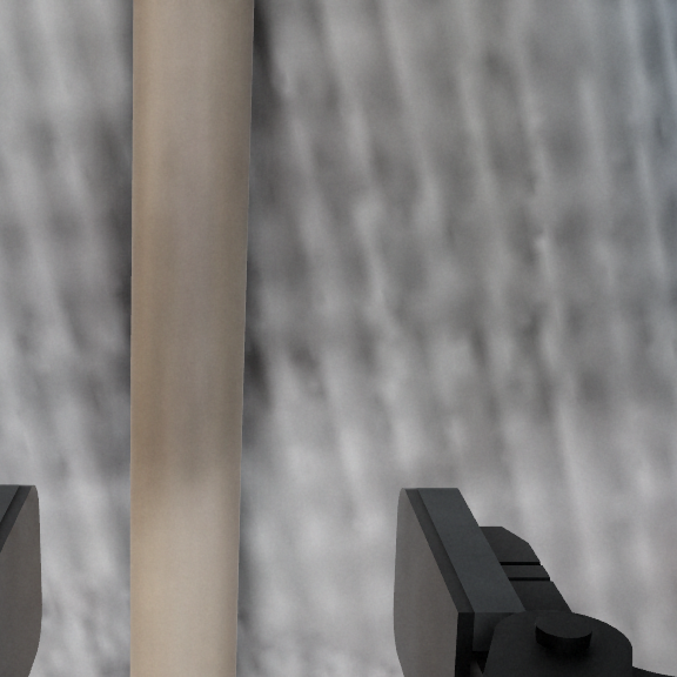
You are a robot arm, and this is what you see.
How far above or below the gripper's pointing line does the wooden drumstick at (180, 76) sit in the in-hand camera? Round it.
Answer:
up by 0.06 meters
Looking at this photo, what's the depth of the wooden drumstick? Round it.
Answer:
about 0.15 meters
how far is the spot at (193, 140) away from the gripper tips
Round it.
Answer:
about 0.05 meters
